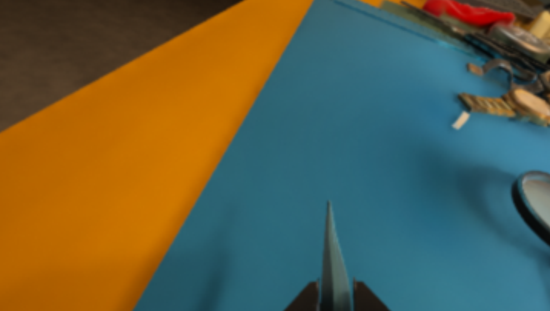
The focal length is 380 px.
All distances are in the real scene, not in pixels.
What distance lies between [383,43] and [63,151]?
0.224m

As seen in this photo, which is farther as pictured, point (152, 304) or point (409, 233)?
point (409, 233)

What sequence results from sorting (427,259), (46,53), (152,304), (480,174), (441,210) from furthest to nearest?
(46,53)
(480,174)
(441,210)
(427,259)
(152,304)

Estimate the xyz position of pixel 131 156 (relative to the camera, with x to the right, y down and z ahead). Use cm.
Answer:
(-4.9, 0.0, 14.3)

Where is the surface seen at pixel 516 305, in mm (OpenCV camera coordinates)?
(90, 55, 131)

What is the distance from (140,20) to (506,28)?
5.253ft

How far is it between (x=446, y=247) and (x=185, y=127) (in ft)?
0.378

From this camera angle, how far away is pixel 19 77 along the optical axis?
1252 millimetres

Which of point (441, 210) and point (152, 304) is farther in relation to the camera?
point (441, 210)

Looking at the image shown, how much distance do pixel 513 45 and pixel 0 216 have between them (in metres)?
0.410

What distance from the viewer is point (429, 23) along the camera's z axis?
0.356m

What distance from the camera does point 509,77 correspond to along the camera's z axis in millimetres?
281

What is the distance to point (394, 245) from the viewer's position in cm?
13.8

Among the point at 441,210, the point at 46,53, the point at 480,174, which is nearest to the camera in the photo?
the point at 441,210

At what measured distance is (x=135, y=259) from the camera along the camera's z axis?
0.116 meters

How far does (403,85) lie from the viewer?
0.774ft

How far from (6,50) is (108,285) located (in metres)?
1.502

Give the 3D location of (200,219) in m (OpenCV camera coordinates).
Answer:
(-0.022, 0.020, 0.128)

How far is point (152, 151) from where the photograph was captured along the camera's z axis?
0.147 m

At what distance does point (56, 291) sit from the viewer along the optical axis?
106 millimetres

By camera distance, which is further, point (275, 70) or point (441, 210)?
point (275, 70)

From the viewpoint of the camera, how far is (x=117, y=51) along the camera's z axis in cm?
147.5

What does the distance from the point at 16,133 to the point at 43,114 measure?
0.038 feet
